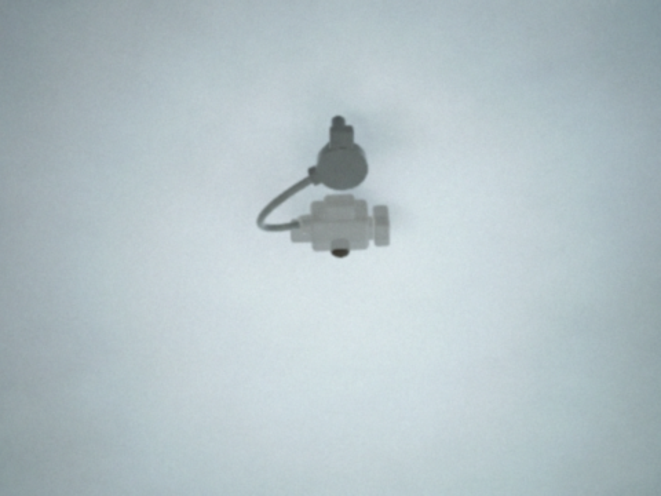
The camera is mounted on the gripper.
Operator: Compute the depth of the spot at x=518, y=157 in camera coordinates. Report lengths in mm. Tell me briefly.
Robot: Depth: 187 millimeters.
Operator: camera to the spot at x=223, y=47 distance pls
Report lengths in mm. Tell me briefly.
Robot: About 169 millimeters from the camera.
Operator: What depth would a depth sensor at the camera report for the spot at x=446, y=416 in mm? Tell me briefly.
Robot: Roughly 239 millimeters.
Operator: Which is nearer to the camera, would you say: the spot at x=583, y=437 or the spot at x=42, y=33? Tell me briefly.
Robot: The nearer one is the spot at x=42, y=33.
